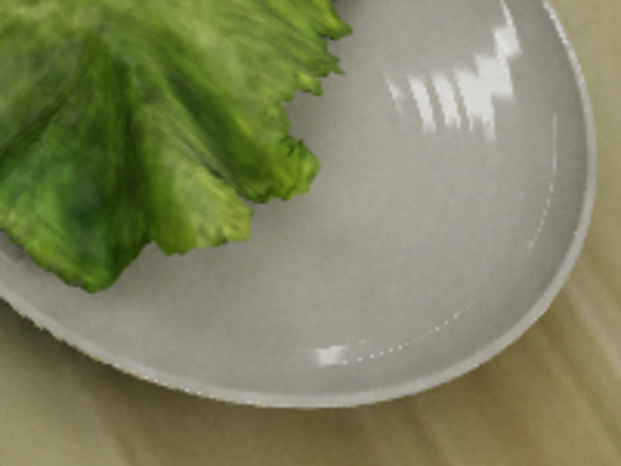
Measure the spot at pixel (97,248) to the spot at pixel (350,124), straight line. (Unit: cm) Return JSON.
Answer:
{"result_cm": 9.0}
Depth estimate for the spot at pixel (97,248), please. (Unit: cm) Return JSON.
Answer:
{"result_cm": 39.5}
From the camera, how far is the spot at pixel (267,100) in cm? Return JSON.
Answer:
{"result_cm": 42.2}
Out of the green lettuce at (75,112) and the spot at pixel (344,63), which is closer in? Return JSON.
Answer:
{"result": "green lettuce at (75,112)"}
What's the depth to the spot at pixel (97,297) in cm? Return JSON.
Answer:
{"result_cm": 39.4}
